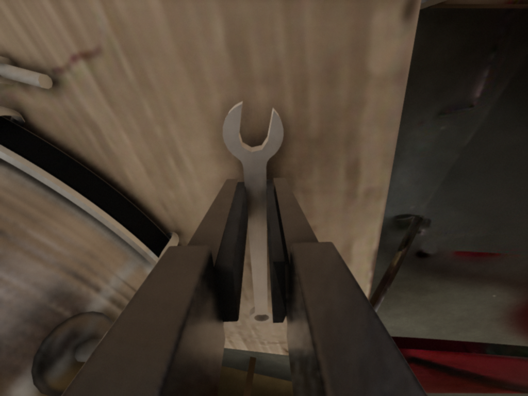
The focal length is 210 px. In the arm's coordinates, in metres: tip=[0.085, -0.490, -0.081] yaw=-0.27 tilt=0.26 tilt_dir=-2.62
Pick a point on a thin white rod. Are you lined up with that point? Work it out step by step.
Thin white rod: pixel (15, 75)
Spot straight below the gripper: (263, 178)
Gap right in the image ≈ -0.085 m
Gap up in the image ≈ 0.039 m
Image right, in the arm's axes = (cos(yaw), sin(yaw)) = (cos(-0.27), sin(-0.27)) = (0.964, -0.267)
Image up, in the arm's axes = (-sin(yaw), cos(yaw)) = (0.267, 0.964)
Move = gap right × image right + gap up × image up = -0.085 × (0.964, -0.267) + 0.039 × (0.267, 0.964) = (-0.072, 0.060) m
Goal = tip + move = (0.085, -0.490) + (-0.072, 0.060) = (0.013, -0.430) m
Distance to move = √((-0.072)² + 0.060²) = 0.094 m
Lined up (within 0.02 m)? 0.094 ≥ 0.02, so no
